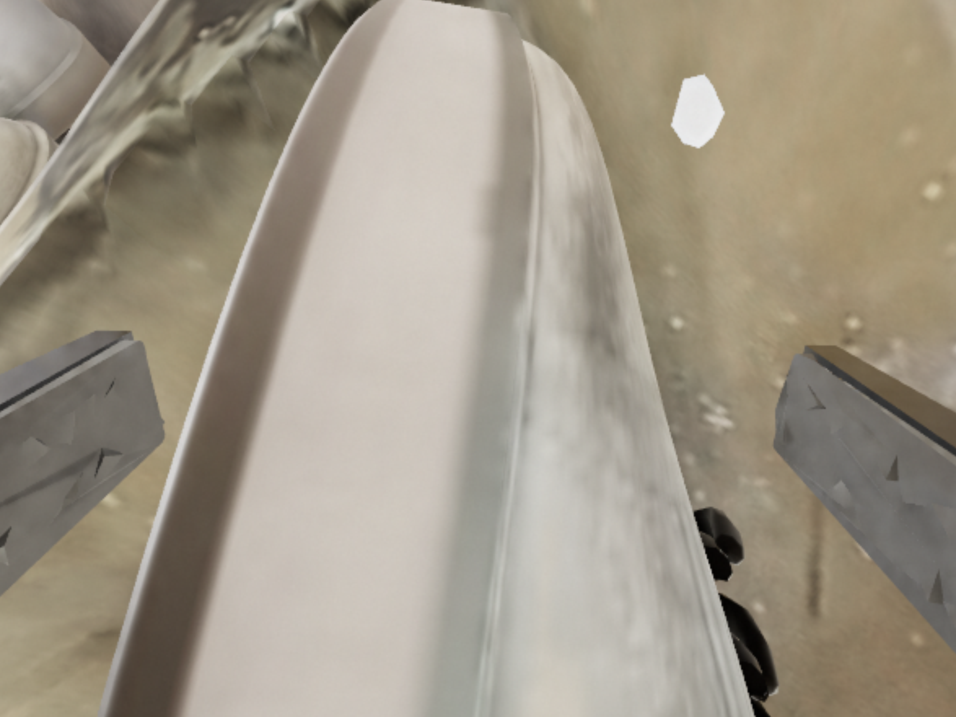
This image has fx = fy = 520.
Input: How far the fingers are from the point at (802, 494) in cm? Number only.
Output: 12.2
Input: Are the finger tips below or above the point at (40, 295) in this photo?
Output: below
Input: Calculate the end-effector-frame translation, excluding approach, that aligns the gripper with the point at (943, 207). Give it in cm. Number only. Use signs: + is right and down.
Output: 9.9, -1.8
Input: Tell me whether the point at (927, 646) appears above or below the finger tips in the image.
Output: below
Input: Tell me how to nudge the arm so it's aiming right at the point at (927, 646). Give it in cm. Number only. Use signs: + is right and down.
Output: 11.7, 9.5
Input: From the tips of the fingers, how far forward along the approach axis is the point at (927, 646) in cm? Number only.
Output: 3.2
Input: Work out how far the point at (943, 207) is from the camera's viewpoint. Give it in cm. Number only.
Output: 11.1
